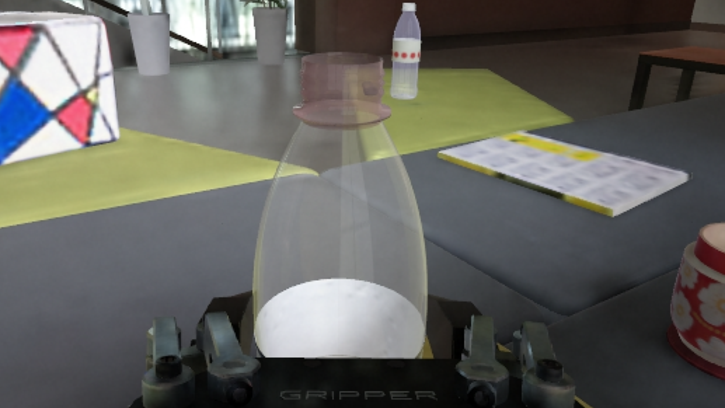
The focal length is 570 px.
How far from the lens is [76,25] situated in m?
0.865

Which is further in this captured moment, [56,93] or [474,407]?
[56,93]

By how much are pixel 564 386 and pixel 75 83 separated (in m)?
0.945

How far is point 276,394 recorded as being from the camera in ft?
0.394

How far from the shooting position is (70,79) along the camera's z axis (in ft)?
2.879

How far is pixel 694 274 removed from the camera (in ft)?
1.509

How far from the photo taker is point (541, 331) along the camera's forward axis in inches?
5.75

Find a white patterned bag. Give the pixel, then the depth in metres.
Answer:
(62, 66), 0.863 metres

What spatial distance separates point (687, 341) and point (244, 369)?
472 mm

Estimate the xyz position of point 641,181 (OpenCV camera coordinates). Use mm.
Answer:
(404, -33, 845)

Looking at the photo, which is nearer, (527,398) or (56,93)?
(527,398)

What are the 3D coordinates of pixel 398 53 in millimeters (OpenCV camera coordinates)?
(84, -348, 1317)

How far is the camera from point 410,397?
121mm

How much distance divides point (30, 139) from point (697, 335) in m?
0.894

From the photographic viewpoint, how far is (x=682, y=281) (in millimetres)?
476

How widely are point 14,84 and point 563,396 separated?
0.918 meters

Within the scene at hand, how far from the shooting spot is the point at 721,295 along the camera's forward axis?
44.2 centimetres

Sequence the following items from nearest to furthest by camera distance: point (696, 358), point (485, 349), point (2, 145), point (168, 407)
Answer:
point (168, 407), point (485, 349), point (696, 358), point (2, 145)

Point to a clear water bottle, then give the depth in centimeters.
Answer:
(312,304), 18.0 centimeters
